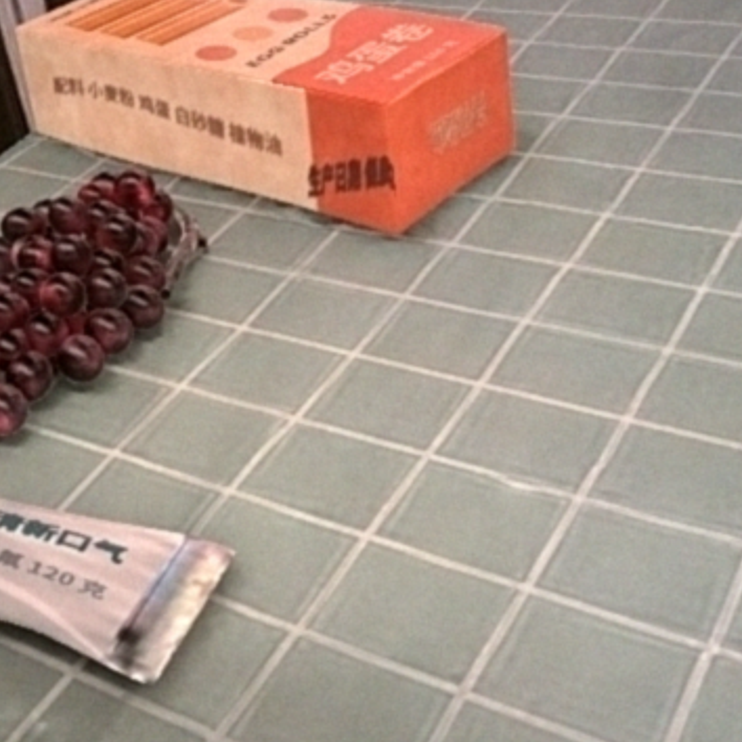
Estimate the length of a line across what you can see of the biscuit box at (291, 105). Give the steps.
True size ~ 23.3 cm
Edges: (23, 63), (515, 140)
Size in pixels = sqrt((515 - 23)**2 + (140 - 63)**2) = 498 px
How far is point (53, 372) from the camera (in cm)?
44.5
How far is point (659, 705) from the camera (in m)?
0.289
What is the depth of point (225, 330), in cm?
44.9
